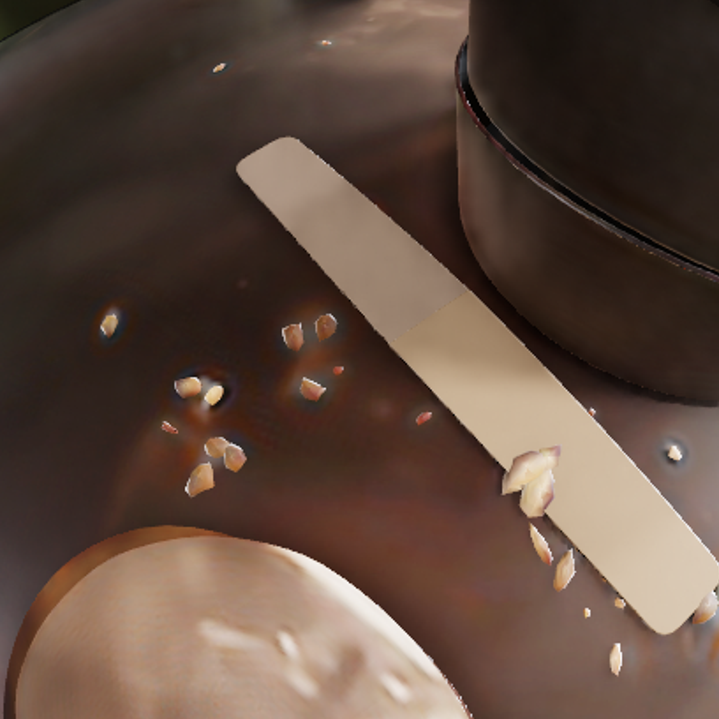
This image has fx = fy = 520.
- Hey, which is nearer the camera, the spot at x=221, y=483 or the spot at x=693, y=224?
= spot at x=693, y=224
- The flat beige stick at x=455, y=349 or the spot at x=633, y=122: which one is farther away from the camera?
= flat beige stick at x=455, y=349
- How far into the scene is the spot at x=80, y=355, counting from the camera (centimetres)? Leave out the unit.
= 17.6
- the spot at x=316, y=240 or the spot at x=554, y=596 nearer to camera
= spot at x=554, y=596
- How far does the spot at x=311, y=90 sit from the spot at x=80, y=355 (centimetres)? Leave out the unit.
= 15.5
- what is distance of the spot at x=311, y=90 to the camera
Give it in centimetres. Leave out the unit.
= 22.9
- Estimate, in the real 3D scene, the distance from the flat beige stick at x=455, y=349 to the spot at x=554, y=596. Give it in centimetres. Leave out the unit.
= 7.2
